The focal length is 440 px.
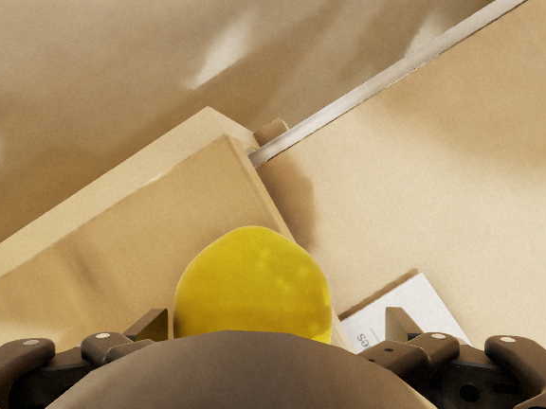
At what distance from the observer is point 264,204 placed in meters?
0.214

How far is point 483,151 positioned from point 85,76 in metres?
0.271

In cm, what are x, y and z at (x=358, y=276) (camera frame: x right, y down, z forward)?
(4.7, 3.9, 23.7)

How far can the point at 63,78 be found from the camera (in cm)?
31.1

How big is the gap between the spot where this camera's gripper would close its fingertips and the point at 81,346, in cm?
8.3

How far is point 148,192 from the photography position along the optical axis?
229mm

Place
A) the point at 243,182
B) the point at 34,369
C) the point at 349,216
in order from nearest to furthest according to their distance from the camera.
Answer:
the point at 34,369
the point at 243,182
the point at 349,216

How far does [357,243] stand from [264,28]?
23.3 centimetres

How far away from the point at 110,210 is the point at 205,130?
0.223ft

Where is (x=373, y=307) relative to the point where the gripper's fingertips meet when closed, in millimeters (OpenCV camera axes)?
(51, 3, 42)

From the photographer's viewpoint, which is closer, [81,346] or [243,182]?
[81,346]

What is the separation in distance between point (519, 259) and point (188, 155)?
6.91 inches

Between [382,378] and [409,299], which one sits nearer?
[382,378]

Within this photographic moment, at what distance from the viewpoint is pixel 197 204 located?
222mm

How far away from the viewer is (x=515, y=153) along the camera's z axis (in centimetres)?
21.9

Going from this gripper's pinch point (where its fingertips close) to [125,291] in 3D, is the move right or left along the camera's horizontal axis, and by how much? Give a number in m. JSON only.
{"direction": "left", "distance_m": 0.079}

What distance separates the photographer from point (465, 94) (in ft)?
0.737

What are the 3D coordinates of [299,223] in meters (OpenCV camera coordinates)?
(0.015, 0.011, 0.245)

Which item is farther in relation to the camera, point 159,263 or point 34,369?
point 159,263

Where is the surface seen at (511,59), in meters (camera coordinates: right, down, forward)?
(0.122, -0.075, 0.220)

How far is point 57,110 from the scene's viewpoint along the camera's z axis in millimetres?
342

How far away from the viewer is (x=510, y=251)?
218 mm

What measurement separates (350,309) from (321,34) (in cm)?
31.2

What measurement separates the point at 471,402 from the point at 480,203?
12.8cm

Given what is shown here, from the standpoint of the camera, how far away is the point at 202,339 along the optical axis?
0.056 meters

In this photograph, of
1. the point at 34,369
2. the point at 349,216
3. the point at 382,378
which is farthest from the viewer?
the point at 349,216

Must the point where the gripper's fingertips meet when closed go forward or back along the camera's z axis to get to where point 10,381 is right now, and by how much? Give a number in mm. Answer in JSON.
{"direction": "back", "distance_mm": 79}
